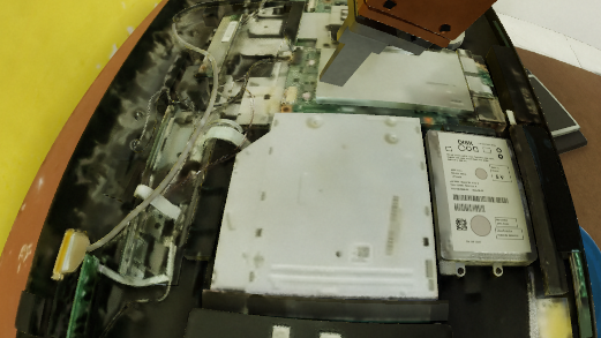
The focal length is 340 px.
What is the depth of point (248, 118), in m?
0.249
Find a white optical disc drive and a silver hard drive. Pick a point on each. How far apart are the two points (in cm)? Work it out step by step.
White optical disc drive: pixel (310, 196), depth ≈ 20.6 cm
Silver hard drive: pixel (490, 209), depth ≈ 20.5 cm
Gap in the image plane ≈ 11.9 cm
Depth gap = 20.6 - 20.5 = 0.1 cm
Distance = √(gap in the image plane² + depth gap²) = √(11.9² + 0.1²) = 11.9 cm
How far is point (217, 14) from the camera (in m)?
0.313
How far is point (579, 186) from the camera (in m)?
0.794
